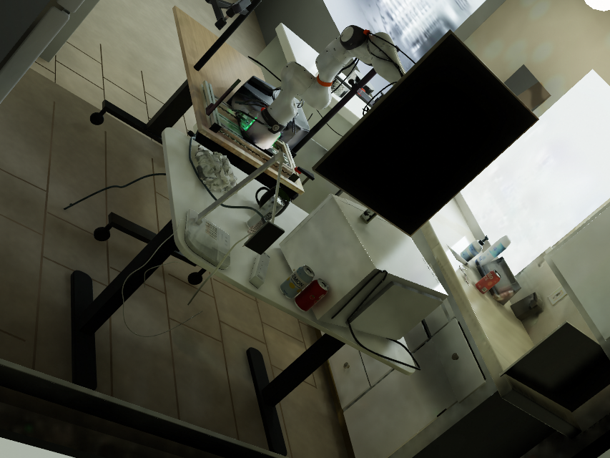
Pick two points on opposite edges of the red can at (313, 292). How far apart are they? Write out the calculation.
True size ~ 13.2 cm
Endpoints: (298, 307), (325, 282)
Apparent size = sqrt((325 - 298)**2 + (307 - 282)**2) = 37 px
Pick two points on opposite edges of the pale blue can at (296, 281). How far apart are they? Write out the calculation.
True size ~ 13.3 cm
Endpoints: (283, 294), (311, 269)
Apparent size = sqrt((311 - 283)**2 + (294 - 269)**2) = 38 px
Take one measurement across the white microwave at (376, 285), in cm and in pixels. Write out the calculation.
True size ~ 63.5 cm
Endpoints: (290, 232), (427, 316)
Apparent size = sqrt((427 - 290)**2 + (316 - 232)**2) = 161 px
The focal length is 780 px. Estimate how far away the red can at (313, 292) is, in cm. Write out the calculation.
Depth = focal length * true size / apparent size = 780 * 13.2 / 37 = 278.3 cm
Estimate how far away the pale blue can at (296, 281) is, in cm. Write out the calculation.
Depth = focal length * true size / apparent size = 780 * 13.3 / 38 = 273.0 cm
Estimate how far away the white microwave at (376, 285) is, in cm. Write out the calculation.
Depth = focal length * true size / apparent size = 780 * 63.5 / 161 = 307.6 cm
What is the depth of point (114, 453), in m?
2.728
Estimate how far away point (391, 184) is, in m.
2.480
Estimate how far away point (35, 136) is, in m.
3.743
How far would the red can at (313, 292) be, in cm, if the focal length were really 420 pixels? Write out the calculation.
Depth = focal length * true size / apparent size = 420 * 13.2 / 37 = 149.8 cm
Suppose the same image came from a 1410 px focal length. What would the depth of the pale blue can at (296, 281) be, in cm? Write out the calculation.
Depth = focal length * true size / apparent size = 1410 * 13.3 / 38 = 493.5 cm
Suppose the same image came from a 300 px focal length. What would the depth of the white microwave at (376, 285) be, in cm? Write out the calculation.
Depth = focal length * true size / apparent size = 300 * 63.5 / 161 = 118.3 cm
